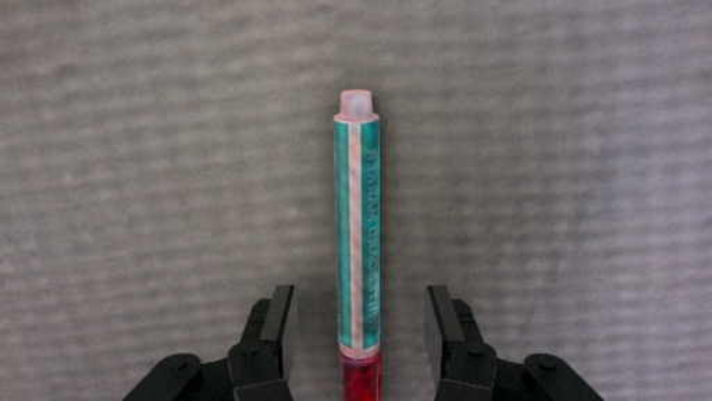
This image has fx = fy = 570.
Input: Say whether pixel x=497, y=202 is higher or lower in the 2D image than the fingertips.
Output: higher
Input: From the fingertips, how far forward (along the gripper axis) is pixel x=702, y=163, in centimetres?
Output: 2.7 cm
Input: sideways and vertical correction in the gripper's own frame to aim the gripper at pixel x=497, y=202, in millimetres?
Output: 51 mm to the right / 32 mm up
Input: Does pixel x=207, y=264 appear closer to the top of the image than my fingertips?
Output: yes
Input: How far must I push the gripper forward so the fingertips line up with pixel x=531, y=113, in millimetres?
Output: 27 mm
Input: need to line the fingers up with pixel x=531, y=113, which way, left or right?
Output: right
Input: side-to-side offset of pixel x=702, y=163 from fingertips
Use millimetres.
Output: 125 mm to the right
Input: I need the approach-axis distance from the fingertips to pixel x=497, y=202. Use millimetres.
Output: 28 mm
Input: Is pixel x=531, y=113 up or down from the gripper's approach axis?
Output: up
